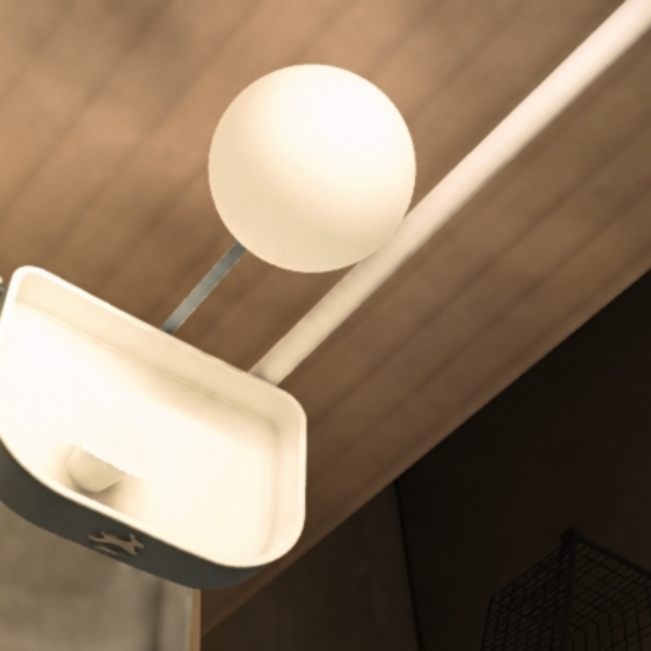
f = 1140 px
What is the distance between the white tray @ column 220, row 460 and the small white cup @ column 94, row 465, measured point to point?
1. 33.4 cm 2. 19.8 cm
2

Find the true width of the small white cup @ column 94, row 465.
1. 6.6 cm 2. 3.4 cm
1

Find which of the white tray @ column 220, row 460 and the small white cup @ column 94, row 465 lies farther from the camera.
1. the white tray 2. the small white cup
1

